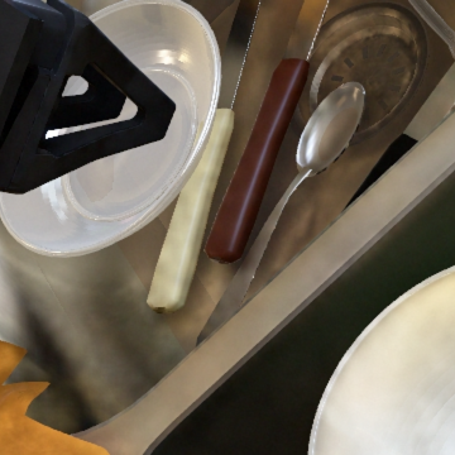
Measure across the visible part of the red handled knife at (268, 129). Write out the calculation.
True size ≈ 1.4 cm
Opposite edges: (254, 124), (285, 136)
Size in pixels = sqrt((285 - 254)^2 + (136 - 124)^2) = 33 px
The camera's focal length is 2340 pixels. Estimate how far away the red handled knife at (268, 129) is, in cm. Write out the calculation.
Depth = focal length * true size / size in pixels = 2340 * 1.4 / 33 = 99.3 cm
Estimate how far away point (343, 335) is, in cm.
77.6
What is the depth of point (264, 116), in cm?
97.7
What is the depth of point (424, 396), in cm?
73.6
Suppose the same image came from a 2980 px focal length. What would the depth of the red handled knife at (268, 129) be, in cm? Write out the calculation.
Depth = focal length * true size / size in pixels = 2980 * 1.4 / 33 = 126.4 cm
